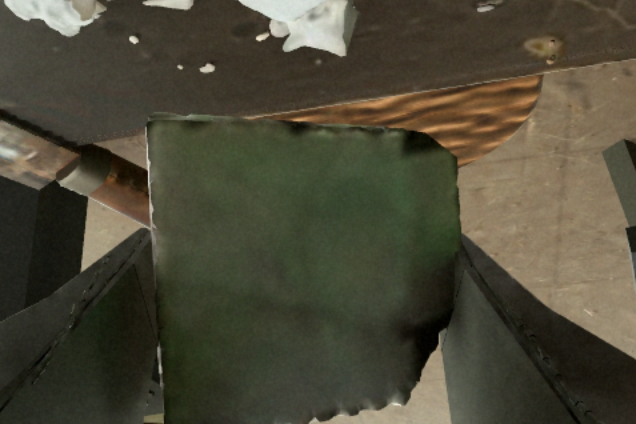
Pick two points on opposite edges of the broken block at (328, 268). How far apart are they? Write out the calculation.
Actual span ≈ 4.3 cm
Edges: (153, 268), (454, 268)
Span in pixels = 454 - 153 = 301 px
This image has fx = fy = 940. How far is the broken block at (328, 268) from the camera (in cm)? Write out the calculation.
Depth = focal length * actual span / span in pixels = 940 * 4.3 / 301 = 13.4 cm
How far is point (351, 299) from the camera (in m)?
0.13
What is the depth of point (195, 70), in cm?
28.1
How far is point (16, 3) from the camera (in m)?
0.25
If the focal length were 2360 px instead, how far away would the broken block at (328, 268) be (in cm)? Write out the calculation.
Depth = focal length * actual span / span in pixels = 2360 * 4.3 / 301 = 33.7 cm
